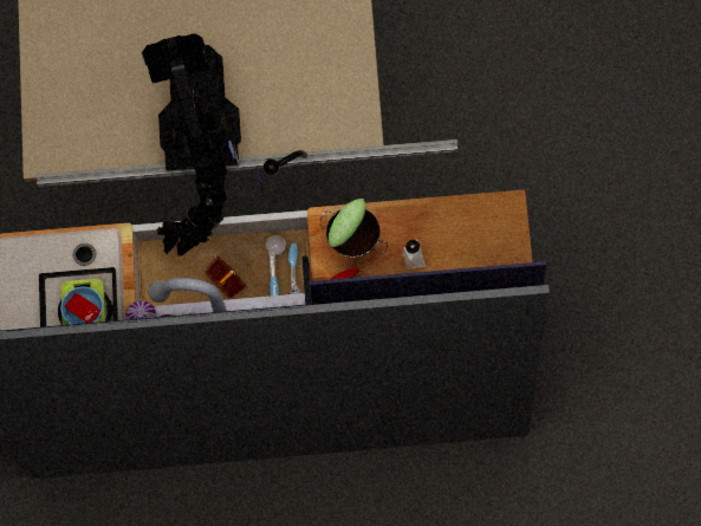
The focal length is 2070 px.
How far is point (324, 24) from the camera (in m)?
4.039
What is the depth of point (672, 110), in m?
4.767
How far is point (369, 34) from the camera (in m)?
4.032
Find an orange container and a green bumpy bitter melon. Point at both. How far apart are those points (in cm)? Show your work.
Orange container: pixel (224, 277), depth ≈ 387.7 cm
Green bumpy bitter melon: pixel (346, 218), depth ≈ 379.5 cm
Difference in the image plane ≈ 25.8 cm
Depth difference = 387.7 − 379.5 = 8.2 cm
Straight-line distance = √(difference in the image plane² + depth difference²) = √(25.8² + 8.2²) = 27.1 cm
